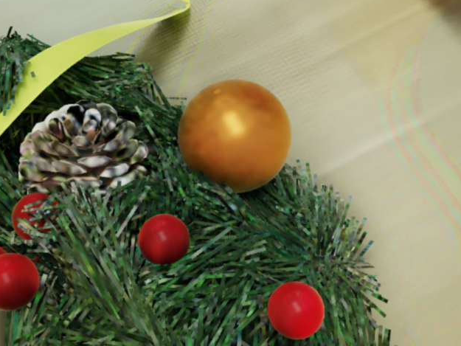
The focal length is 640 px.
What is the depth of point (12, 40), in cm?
25.9
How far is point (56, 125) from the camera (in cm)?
21.3
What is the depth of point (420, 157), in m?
0.274
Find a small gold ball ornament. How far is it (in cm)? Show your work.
Pixel: (239, 147)
Edge pixels: (185, 108), (286, 161)
Apparent size = sqrt((286 - 185)^2 + (161 - 108)^2) = 114 px
Actual size ≈ 3.8 cm
Depth = focal length * actual size / apparent size = 640 * 3.8 / 114 = 21.3 cm
